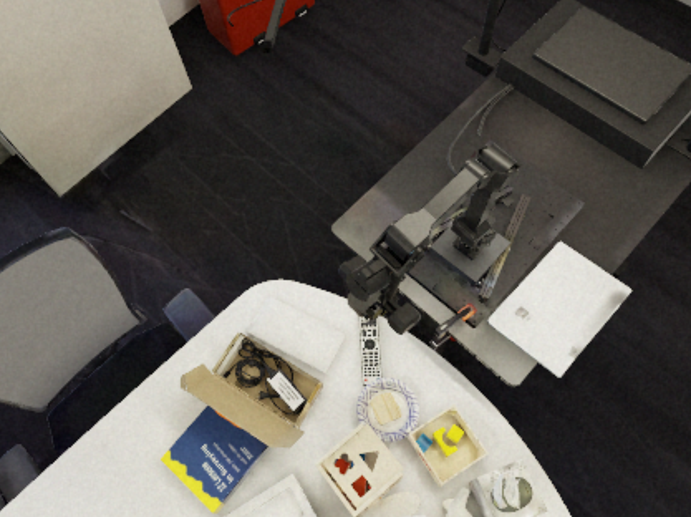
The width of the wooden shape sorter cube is 15 centimetres.
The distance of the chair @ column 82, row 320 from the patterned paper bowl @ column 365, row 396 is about 81 centimetres.
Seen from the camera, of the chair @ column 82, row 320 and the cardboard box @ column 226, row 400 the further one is the chair.
